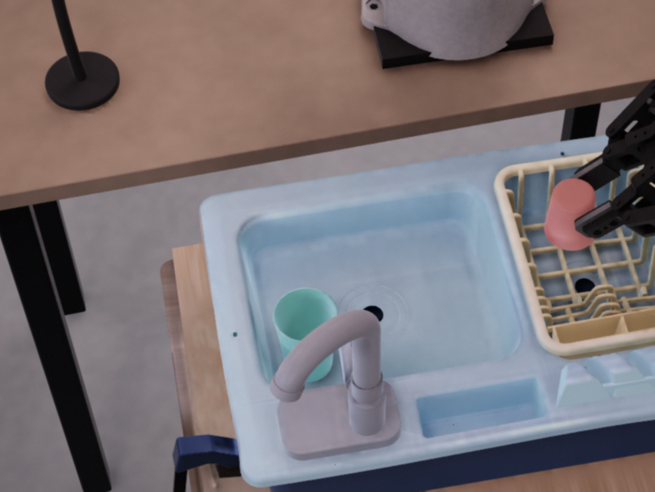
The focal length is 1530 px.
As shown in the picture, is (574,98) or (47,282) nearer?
(574,98)

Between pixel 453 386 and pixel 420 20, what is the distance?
1.487 ft

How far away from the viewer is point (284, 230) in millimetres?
1271

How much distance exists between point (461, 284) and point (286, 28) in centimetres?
39.0

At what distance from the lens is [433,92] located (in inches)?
57.98

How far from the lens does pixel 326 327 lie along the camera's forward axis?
98.7 centimetres

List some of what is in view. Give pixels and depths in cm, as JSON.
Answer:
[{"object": "gray toy faucet spout", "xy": [327, 335], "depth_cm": 98.4}, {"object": "blue clamp", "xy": [211, 452], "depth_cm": 116.8}, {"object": "yellow dish rack", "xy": [642, 325], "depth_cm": 119.5}, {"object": "red cup", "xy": [564, 195], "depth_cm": 120.6}]

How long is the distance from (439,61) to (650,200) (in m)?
0.382

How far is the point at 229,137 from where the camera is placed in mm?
1445

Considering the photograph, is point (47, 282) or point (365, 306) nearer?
point (365, 306)

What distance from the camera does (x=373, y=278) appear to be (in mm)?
1274

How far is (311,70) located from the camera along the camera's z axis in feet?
4.900

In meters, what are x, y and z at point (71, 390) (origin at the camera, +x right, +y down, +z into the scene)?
(-0.296, 0.167, 1.769)

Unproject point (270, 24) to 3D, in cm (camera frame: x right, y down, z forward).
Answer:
(-5.7, -22.0, 153.1)

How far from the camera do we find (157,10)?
1.547 metres

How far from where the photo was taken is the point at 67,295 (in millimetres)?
2102

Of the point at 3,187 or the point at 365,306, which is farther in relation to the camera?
the point at 3,187

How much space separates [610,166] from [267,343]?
30.7cm
